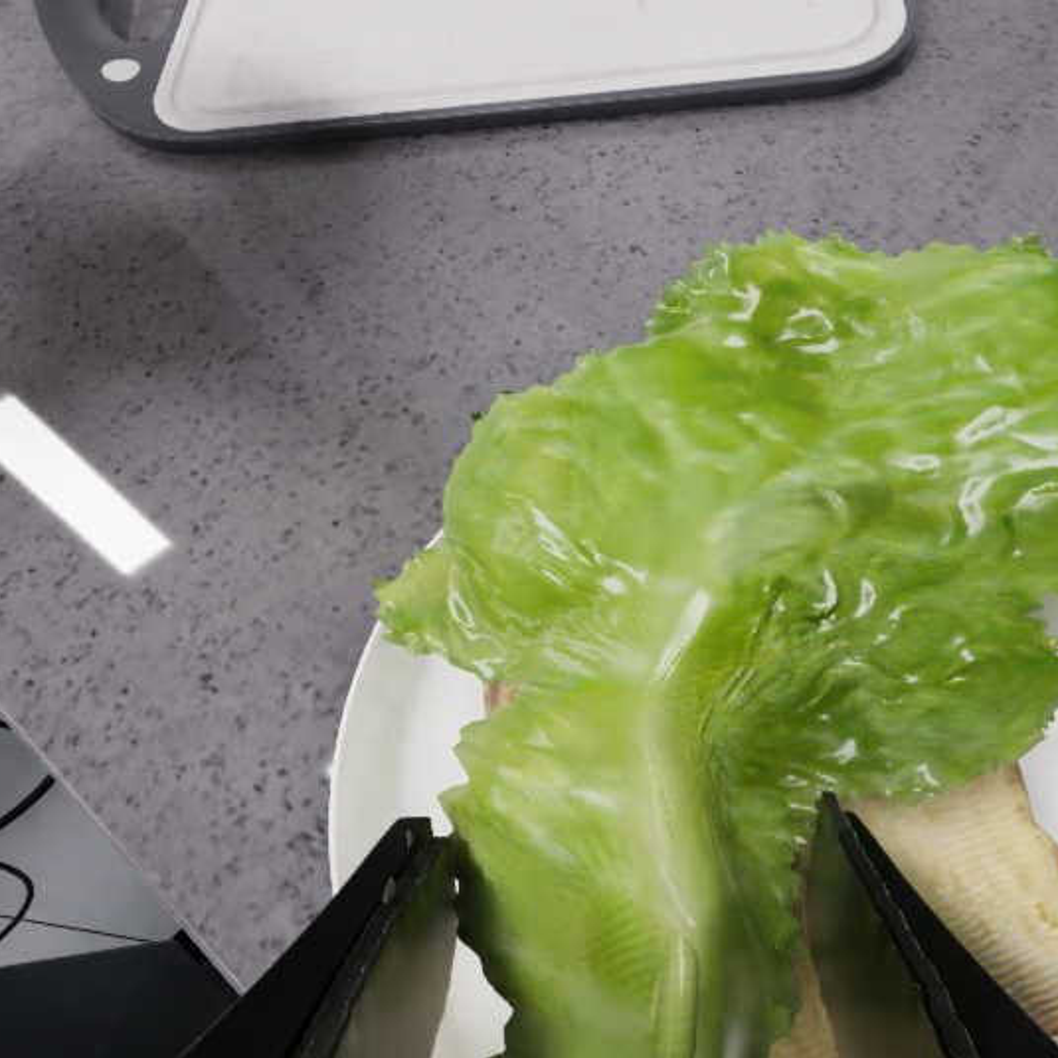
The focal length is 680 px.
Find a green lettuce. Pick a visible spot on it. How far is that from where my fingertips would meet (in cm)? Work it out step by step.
Where the fingertips would meet: at (624, 857), depth ≈ 10.3 cm
Green lettuce: at (681, 734), depth ≈ 10.1 cm
Ahead = object depth - fingertip depth = 10.1 - 10.3 = -0.2 cm
Right of the fingertips ≈ 0.8 cm
Down from the fingertips ≈ -1.9 cm
Distance = sqrt(ahead^2 + right^2 + down^2) = sqrt((-0.2)^2 + 0.8^2 + (-1.9)^2) = 2.1 cm
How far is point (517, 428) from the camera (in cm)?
13.1
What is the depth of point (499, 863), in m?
0.100
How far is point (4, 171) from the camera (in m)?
0.271
